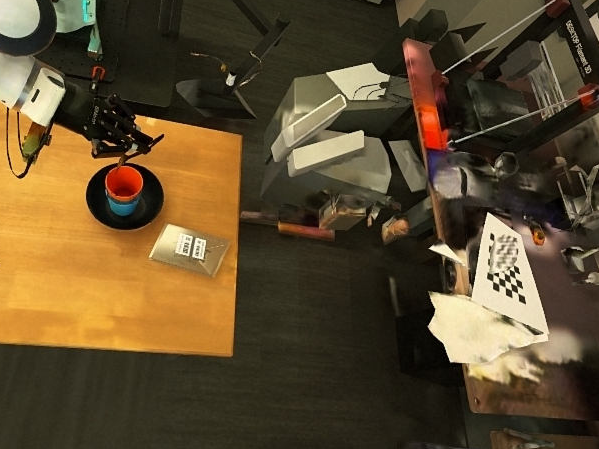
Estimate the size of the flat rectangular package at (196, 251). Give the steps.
True span ≈ 16.1 cm
Edges: (157, 240), (222, 259)
Apparent span = sqrt((222 - 157)^2 + (259 - 240)^2) = 68 px
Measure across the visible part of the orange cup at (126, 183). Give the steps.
True span ≈ 7.8 cm
Edges: (106, 183), (142, 183)
Apparent span = 142 - 106 = 36 px
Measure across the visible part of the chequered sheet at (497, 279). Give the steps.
True span ≈ 18.5 cm
Edges: (469, 288), (530, 269)
Apparent span = sqrt((530 - 469)^2 + (288 - 269)^2) = 64 px
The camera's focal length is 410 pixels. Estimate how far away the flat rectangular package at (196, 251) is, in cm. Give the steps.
Distance = focal length * true span / apparent span = 410 * 16.1 / 68 = 97.1 cm
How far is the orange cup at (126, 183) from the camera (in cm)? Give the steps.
Distance = focal length * true span / apparent span = 410 * 7.8 / 36 = 88.8 cm
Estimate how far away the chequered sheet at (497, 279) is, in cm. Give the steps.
Distance = focal length * true span / apparent span = 410 * 18.5 / 64 = 118.5 cm
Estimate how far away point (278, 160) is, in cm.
173.9
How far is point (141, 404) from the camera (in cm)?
149.0
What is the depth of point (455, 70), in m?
1.495
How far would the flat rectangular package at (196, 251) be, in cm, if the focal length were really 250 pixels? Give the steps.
Distance = focal length * true span / apparent span = 250 * 16.1 / 68 = 59.2 cm
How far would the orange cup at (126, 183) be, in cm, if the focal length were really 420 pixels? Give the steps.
Distance = focal length * true span / apparent span = 420 * 7.8 / 36 = 91.0 cm
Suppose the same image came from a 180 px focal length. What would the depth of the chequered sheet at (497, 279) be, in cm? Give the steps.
Distance = focal length * true span / apparent span = 180 * 18.5 / 64 = 52.0 cm
